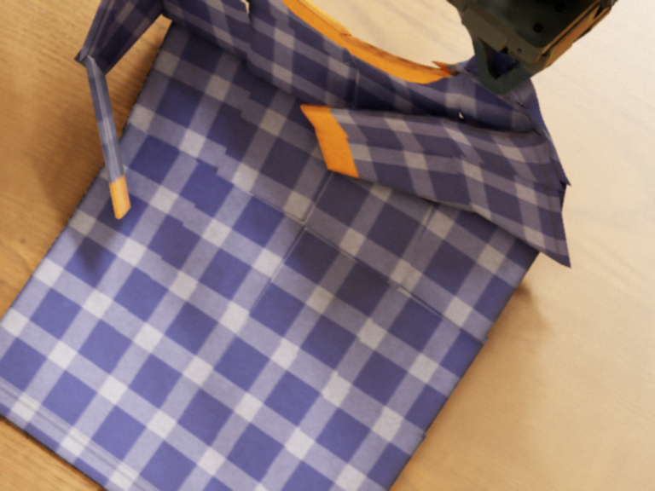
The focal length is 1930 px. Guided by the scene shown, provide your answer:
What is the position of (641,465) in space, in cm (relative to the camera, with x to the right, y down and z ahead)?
(19.4, 13.6, 119.1)

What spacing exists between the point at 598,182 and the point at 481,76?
19.1 cm

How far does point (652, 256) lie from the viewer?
48.10 inches

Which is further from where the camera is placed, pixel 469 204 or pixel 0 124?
pixel 0 124

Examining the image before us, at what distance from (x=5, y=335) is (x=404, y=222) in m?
0.268

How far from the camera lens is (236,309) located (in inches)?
48.63

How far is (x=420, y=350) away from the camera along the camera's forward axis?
3.993 feet

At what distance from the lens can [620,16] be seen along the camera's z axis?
1261 millimetres

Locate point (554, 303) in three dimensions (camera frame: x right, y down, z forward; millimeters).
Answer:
(144, 36, 1221)

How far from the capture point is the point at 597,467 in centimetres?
119.4

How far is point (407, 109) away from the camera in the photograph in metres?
1.179

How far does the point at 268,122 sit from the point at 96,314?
167 millimetres

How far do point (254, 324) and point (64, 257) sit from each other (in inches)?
5.27

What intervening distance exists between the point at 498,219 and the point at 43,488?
33.5 cm

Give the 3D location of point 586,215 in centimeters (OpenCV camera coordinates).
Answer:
(16.5, -1.9, 123.2)

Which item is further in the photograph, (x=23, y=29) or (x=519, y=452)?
(x=23, y=29)

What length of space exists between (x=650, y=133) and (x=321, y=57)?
0.729 feet

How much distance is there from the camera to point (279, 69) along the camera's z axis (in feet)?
4.031

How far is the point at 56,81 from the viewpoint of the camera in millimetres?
1290

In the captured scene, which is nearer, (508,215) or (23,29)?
(508,215)

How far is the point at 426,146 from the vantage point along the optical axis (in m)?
1.173
